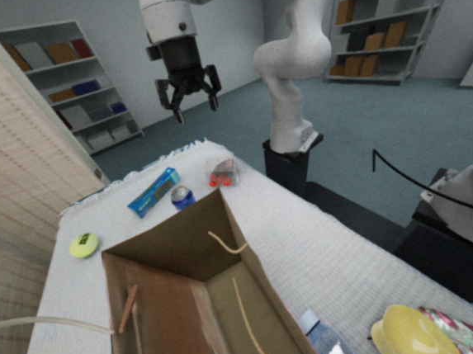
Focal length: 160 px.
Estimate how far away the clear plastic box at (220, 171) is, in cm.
61.7
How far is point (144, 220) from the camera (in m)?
0.561
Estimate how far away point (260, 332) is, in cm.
29.6
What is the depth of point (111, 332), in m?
0.127
